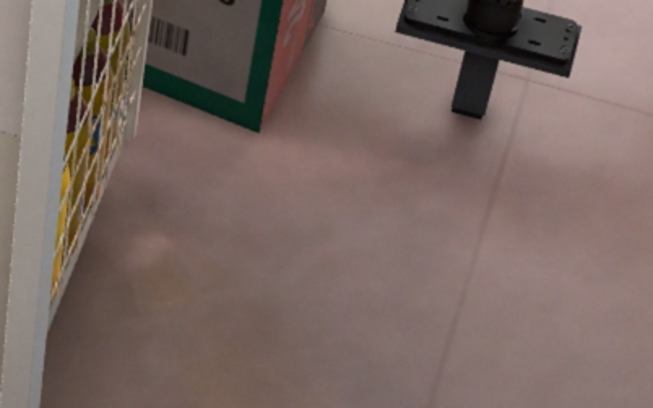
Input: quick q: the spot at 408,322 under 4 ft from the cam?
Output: no
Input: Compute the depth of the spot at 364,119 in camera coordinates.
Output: 10.5 ft
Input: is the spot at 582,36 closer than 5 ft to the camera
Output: no
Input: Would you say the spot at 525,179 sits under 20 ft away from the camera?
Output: yes
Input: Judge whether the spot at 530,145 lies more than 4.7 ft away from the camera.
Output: yes
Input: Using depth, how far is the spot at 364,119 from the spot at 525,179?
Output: 0.7 ft
